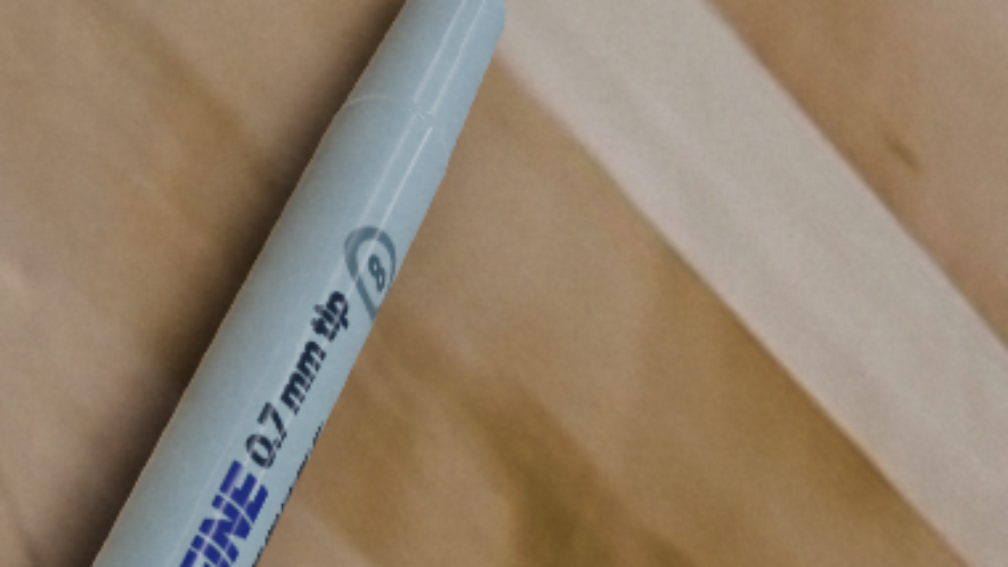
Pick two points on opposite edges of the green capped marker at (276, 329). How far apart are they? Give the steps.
Physical size ≈ 1.0 cm
Endpoints: (230, 306), (352, 367)
Size in the image = √((352 - 230)² + (367 - 306)²) = 136 px
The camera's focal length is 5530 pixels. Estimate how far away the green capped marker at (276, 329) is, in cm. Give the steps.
Depth = focal length × physical size / size in the image = 5530 × 1.0 / 136 = 40.7 cm
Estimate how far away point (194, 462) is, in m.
0.396
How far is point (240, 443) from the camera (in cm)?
39.8
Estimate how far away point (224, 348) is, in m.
0.408
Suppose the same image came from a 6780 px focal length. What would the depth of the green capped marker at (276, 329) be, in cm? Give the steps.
Depth = focal length × physical size / size in the image = 6780 × 1.0 / 136 = 49.9 cm
